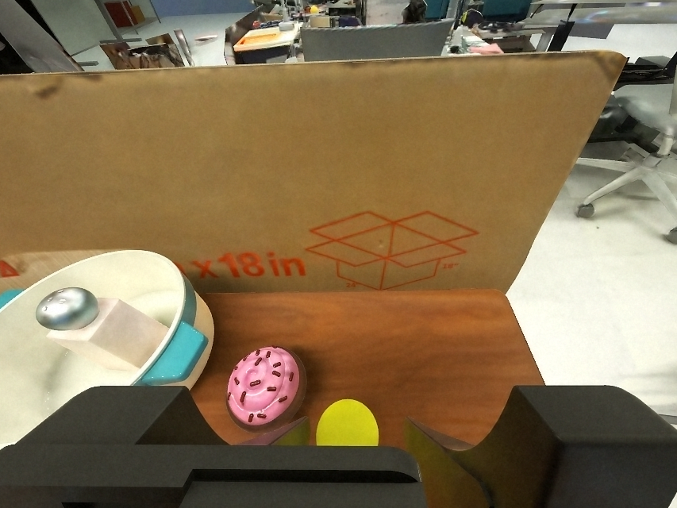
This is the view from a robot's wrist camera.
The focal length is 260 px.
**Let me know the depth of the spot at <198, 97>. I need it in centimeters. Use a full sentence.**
From the lens, the spot at <198, 97> is about 17.4 centimetres away.

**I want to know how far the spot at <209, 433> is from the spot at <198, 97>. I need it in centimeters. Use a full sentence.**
The straight-line distance between the spot at <209, 433> and the spot at <198, 97> is 19.3 centimetres.

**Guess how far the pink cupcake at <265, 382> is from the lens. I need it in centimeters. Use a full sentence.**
Looking through the camera, the pink cupcake at <265, 382> is about 15.1 centimetres away.

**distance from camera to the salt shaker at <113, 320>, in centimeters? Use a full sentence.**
The salt shaker at <113, 320> sits 17.7 centimetres from the camera.

